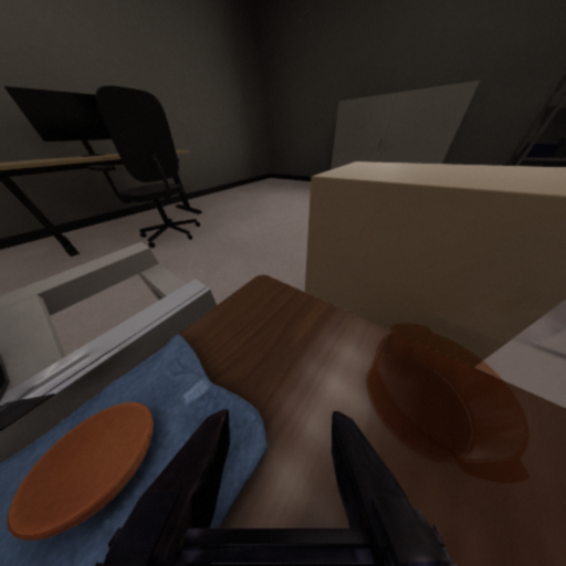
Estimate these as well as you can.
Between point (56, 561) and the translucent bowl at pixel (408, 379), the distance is 24.2cm.
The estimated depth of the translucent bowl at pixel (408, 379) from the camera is 15.7cm.
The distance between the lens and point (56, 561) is 8.5cm.
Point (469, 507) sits 10.5cm from the camera.
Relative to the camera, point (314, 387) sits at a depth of 15.8cm.
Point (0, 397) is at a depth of 15.6cm.
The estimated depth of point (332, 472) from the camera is 11.8cm.
